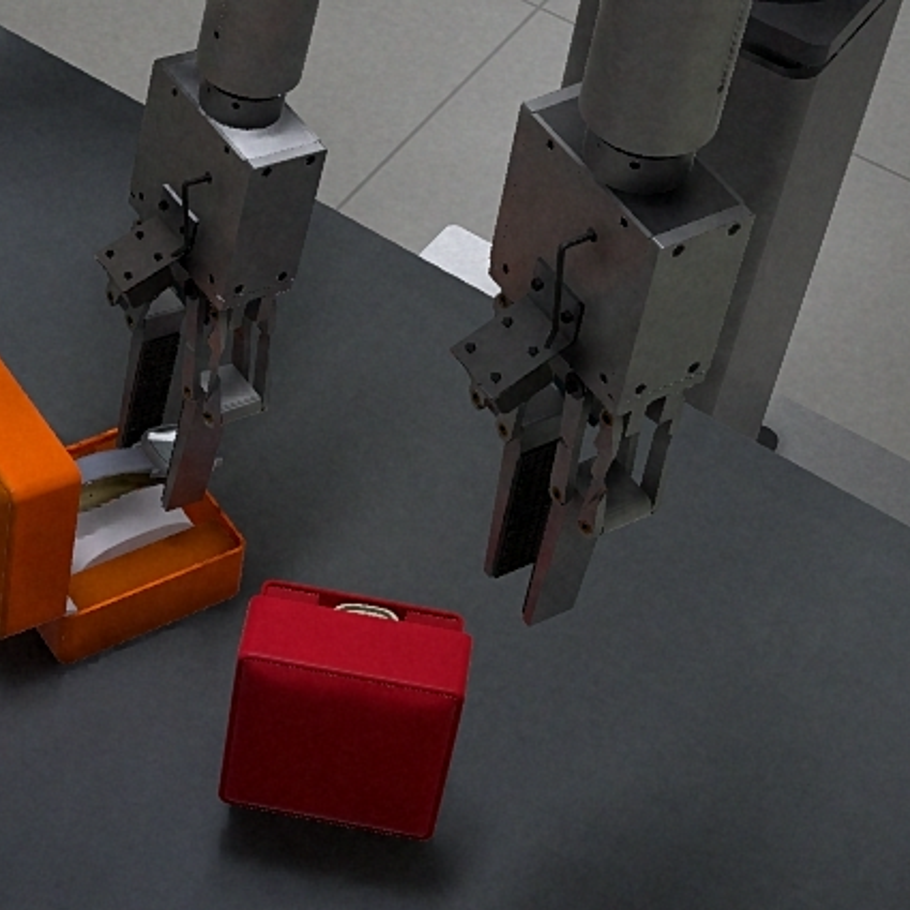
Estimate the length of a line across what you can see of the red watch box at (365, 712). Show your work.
Physical size ≈ 9.9 cm
Endpoints: (233, 688), (458, 730)
Size in the image = √((458 − 233)² + (730 − 688)²) = 229 px
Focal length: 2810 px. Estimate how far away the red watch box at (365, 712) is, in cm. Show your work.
Distance = focal length × physical size / size in the image = 2810 × 9.9 / 229 = 121.5 cm
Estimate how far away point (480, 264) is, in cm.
218.1
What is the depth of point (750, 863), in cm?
132.0
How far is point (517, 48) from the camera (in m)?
2.868
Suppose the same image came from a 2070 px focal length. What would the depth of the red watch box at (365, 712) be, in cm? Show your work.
Distance = focal length × physical size / size in the image = 2070 × 9.9 / 229 = 89.5 cm
